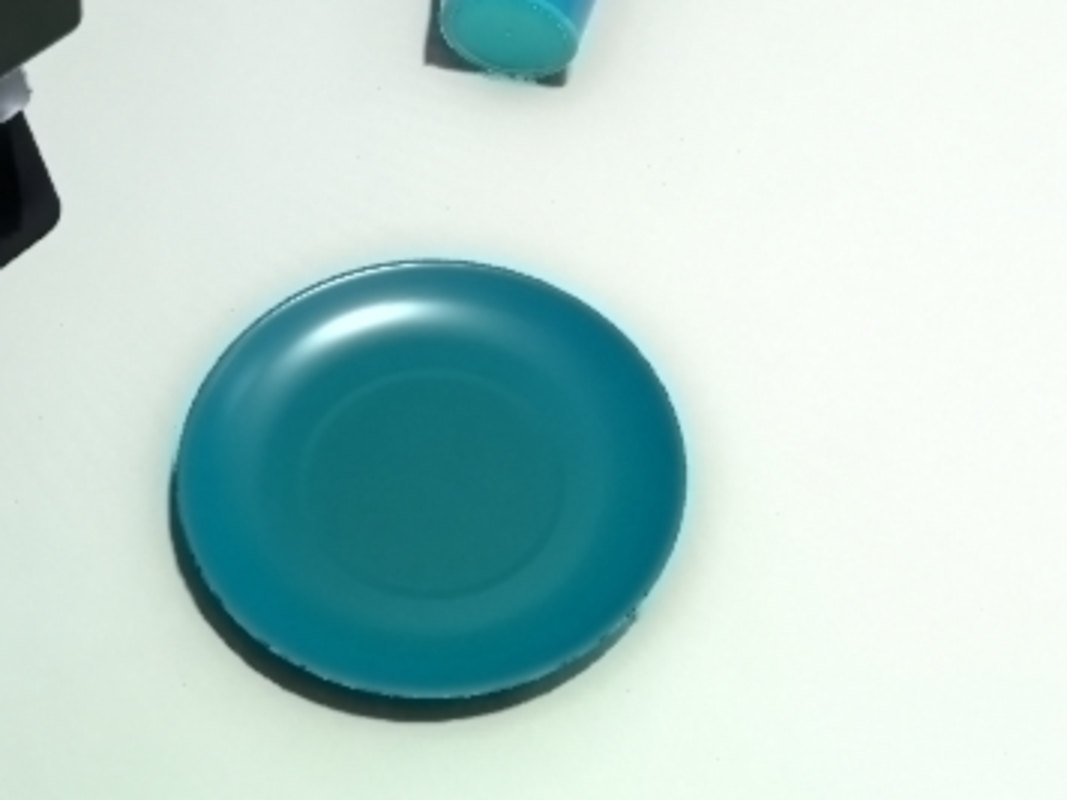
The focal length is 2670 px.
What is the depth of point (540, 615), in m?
0.493
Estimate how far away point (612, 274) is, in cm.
55.2
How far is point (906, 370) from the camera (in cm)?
53.6
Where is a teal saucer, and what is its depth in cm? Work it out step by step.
Location: (502, 474)
Edge pixels: (176, 477), (685, 477)
Size in pixels = 685 - 176 = 509 px
Actual size: about 9.7 cm
Depth = focal length * actual size / size in pixels = 2670 * 9.7 / 509 = 50.9 cm
